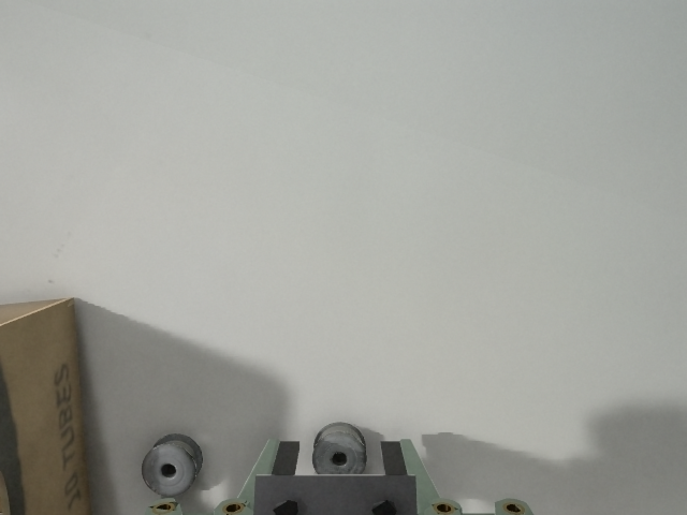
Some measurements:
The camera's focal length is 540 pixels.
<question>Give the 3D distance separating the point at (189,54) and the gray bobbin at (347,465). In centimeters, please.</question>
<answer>17.5 cm</answer>
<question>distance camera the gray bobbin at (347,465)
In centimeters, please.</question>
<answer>21.7 cm</answer>
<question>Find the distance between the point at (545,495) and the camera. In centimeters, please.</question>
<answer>23.1 cm</answer>
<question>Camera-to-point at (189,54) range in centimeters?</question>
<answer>21.5 cm</answer>
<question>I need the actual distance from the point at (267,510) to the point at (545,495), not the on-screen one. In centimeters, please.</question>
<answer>18.3 cm</answer>
